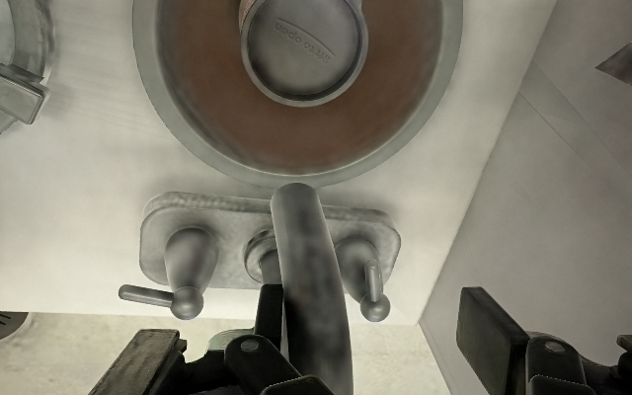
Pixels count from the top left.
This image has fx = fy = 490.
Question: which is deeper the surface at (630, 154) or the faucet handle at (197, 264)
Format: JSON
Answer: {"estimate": "faucet handle at (197, 264)"}

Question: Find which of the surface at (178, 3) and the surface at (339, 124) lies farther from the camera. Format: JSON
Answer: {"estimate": "surface at (339, 124)"}

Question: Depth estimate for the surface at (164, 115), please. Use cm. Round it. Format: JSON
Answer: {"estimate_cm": 25}

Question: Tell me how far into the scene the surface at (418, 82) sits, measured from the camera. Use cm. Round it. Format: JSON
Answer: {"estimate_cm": 28}

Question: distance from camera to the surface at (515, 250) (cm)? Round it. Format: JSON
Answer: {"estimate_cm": 27}

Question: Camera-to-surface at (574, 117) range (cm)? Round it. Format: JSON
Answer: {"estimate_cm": 24}

